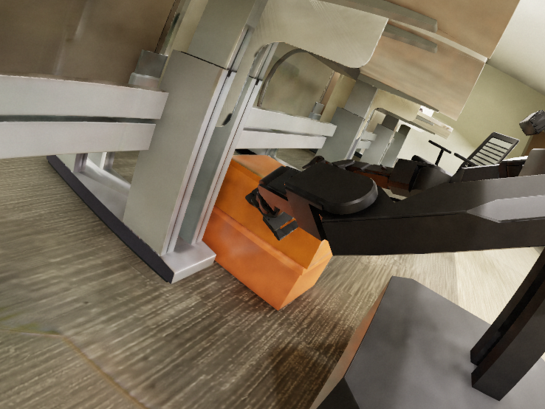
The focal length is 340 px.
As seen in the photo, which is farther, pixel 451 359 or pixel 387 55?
pixel 387 55

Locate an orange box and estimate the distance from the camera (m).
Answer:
[241, 228], 1.036 m

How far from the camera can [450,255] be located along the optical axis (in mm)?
2226

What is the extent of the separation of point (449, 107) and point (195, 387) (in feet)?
5.00

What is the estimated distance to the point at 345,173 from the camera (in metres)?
0.51

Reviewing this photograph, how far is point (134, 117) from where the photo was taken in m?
0.76

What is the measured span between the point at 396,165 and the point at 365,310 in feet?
1.77

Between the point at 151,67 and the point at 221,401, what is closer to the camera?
the point at 221,401

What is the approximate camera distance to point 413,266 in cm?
175.9

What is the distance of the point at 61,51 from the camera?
666 mm

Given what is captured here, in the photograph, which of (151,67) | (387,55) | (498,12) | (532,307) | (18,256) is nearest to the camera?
(498,12)

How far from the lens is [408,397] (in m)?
0.48

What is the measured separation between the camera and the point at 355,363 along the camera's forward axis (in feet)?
1.71

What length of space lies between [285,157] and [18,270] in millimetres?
2388

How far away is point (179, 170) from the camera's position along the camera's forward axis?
0.83 meters

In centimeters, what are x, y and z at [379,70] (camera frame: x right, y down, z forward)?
(49.2, -62.4, 144.3)

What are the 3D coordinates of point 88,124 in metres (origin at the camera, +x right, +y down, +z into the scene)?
(-0.410, -0.174, 0.668)

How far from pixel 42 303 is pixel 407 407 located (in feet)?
2.54
